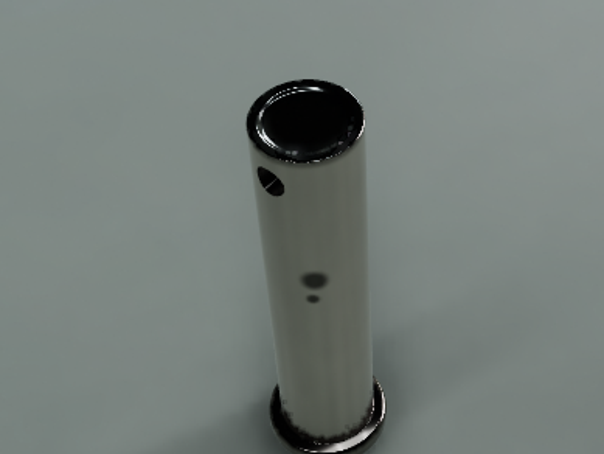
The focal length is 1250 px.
Please determine how far apart pixel 593,45 and pixel 294,148 are. Report lengths in millimetres. Format: JSON
=> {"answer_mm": 120}
From the camera's point of view, is the silver metal pin @ 315,331 or pixel 294,148 farther away? Format: JSON
=> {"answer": "silver metal pin @ 315,331"}
I'd like to know which is nearer the camera: pixel 148,3 or pixel 53,331. Format: JSON
=> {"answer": "pixel 53,331"}
Distance of pixel 593,45 from the lens? Report lengths in millimetres. Format: JSON
=> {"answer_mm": 245}
Q: distance between pixel 148,3 and pixel 294,260? Report lengths in millimetres. Format: JSON
=> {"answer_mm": 122}
I'd like the distance from the camera to pixel 325,364. Report lengths in millimetres. Format: JSON
=> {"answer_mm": 171}
Looking from the camera, how much further away is pixel 5,160 than pixel 294,260? Report lengths in millimetres. Format: JSON
=> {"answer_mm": 79}
How far are pixel 5,160 and the silver metal pin @ 315,331 from each other? Report lengths in millimetres. Format: JSON
=> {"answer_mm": 93}
